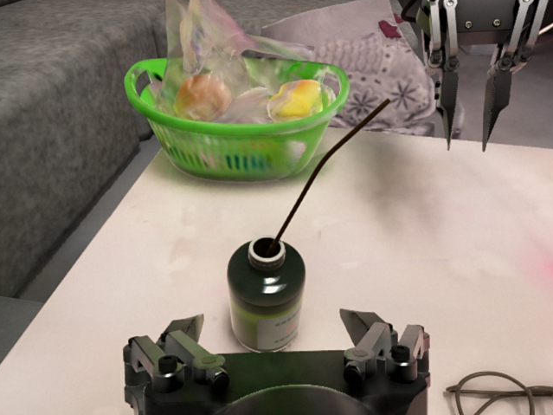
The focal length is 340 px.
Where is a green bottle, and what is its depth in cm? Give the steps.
Pixel: (273, 324)
Opposite edges: (228, 293), (303, 293)
Size in the image = 303 − 228 = 75 px
True size ≈ 5.5 cm
Depth = focal length × true size ÷ size in the image = 340 × 5.5 ÷ 75 = 24.9 cm
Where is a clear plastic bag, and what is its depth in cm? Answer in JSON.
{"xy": [200, 35], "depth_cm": 30.6}
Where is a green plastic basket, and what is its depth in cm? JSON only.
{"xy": [230, 143], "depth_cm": 39.2}
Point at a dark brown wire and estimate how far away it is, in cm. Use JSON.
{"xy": [289, 219], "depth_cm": 22.9}
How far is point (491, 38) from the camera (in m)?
0.28
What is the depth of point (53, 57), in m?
0.90
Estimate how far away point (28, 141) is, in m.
0.80
